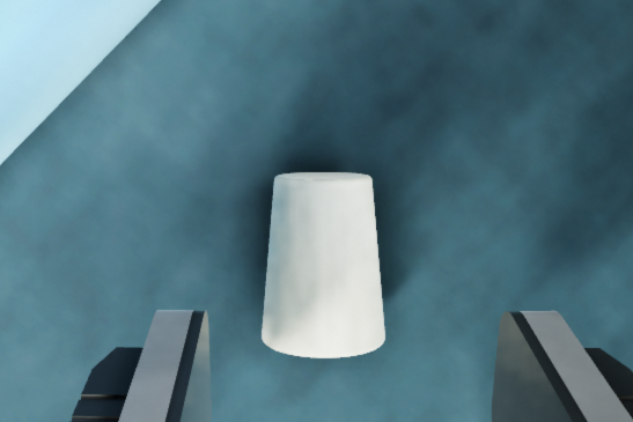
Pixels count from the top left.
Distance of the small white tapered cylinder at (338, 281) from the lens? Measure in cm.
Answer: about 12.0 centimeters
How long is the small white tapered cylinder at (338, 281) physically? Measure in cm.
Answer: about 2.8 centimeters
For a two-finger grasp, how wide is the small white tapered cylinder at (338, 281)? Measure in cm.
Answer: about 1.8 centimeters
